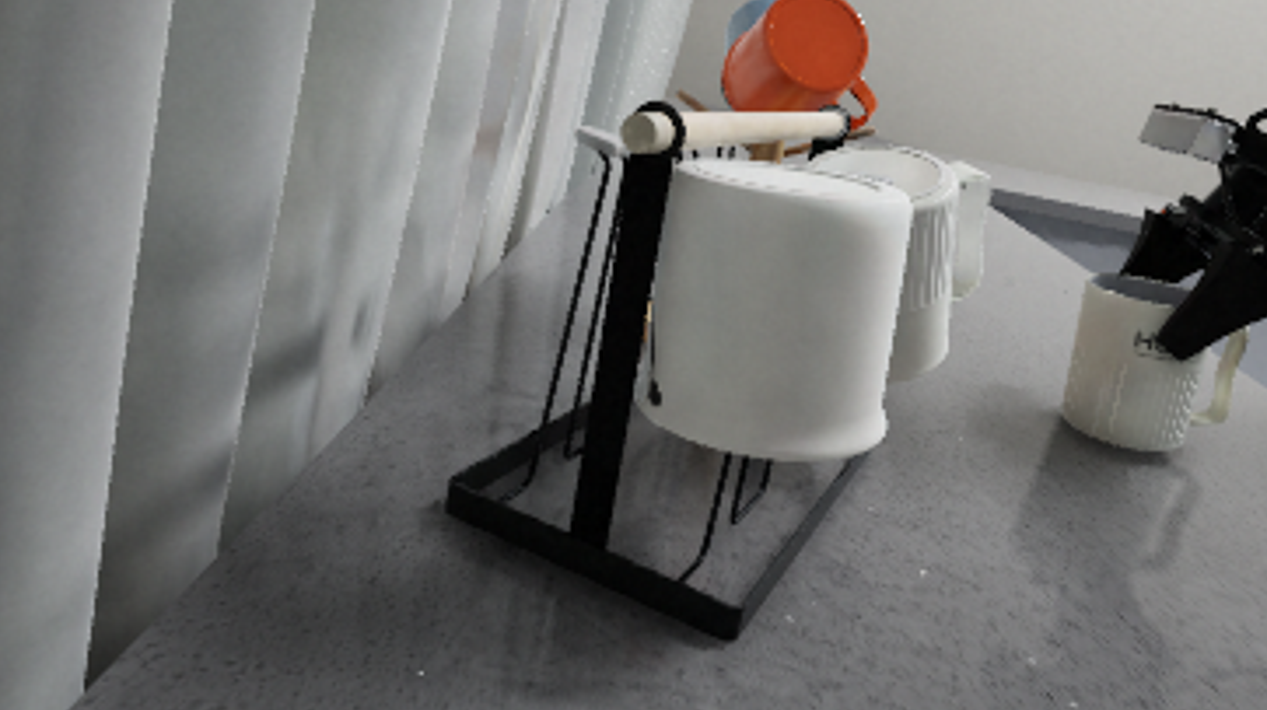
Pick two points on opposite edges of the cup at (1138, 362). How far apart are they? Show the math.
True size ≈ 10.8 cm
Edges: (1071, 349), (1231, 381)
Size in the image = √((1231 - 1071)² + (381 - 349)²) = 163 px
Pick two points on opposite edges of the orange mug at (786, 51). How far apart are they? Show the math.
True size ≈ 7.8 cm
Edges: (735, 42), (864, 65)
Size in the image = √((864 - 735)² + (65 - 42)²) = 131 px
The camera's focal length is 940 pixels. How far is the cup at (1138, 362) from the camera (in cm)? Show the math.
Distance = focal length × true size / size in the image = 940 × 10.8 / 163 = 62.3 cm
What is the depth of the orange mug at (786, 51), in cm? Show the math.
Distance = focal length × true size / size in the image = 940 × 7.8 / 131 = 56.0 cm
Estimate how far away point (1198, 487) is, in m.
0.565
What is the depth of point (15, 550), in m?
0.224
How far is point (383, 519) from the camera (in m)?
0.370
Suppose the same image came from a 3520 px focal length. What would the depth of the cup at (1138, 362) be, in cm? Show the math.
Distance = focal length × true size / size in the image = 3520 × 10.8 / 163 = 233.2 cm
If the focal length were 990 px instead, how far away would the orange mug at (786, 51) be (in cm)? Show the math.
Distance = focal length × true size / size in the image = 990 × 7.8 / 131 = 58.9 cm
